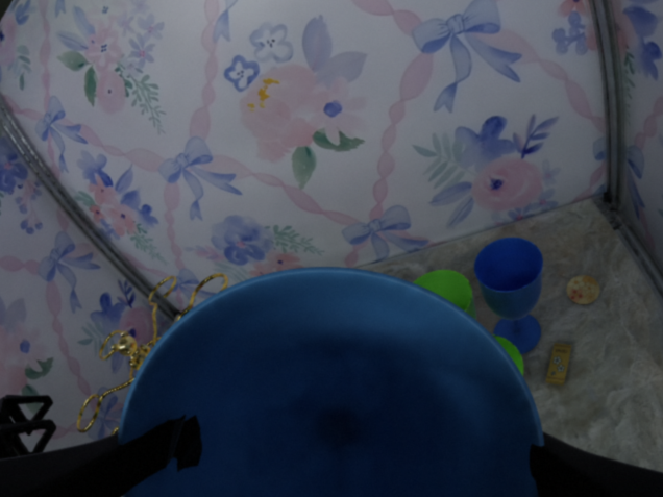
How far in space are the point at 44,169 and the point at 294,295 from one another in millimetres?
954

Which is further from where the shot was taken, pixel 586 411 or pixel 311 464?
pixel 586 411

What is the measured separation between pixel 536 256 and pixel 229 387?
37.6 cm

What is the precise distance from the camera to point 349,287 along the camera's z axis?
0.226ft

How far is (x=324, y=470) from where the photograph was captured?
4.85 inches

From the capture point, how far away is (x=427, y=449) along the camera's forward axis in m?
0.104

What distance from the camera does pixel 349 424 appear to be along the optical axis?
0.473ft

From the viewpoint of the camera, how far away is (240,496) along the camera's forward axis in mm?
88

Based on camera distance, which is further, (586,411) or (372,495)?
(586,411)

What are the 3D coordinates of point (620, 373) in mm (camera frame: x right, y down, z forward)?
(380, 175, 315)

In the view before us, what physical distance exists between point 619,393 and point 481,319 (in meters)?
0.251

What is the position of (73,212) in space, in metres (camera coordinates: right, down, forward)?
(-0.677, -0.084, 0.711)

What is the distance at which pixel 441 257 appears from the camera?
633mm

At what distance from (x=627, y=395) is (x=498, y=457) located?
0.434 metres

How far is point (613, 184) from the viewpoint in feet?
1.629

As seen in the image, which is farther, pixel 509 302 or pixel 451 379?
pixel 509 302

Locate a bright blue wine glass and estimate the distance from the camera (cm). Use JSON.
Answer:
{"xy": [498, 282], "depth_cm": 41.8}

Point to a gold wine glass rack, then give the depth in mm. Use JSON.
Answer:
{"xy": [129, 345], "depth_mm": 297}

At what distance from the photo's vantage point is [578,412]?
0.320 metres
